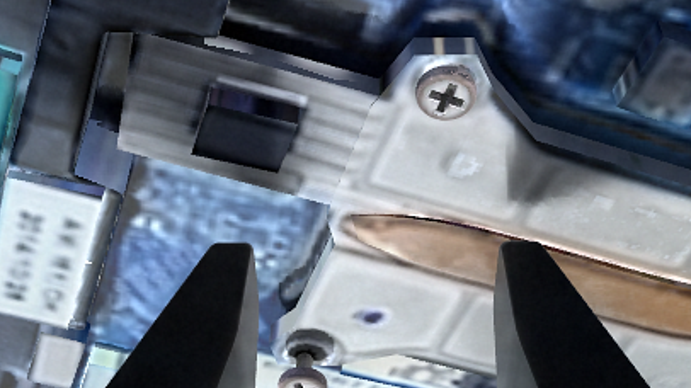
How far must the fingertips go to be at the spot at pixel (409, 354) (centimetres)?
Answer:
~2.7 centimetres.
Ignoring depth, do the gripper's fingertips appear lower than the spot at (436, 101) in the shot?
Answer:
Yes.
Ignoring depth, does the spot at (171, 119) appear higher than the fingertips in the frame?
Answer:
Yes.
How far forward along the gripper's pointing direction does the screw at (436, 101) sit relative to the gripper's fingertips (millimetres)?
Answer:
~8 millimetres.
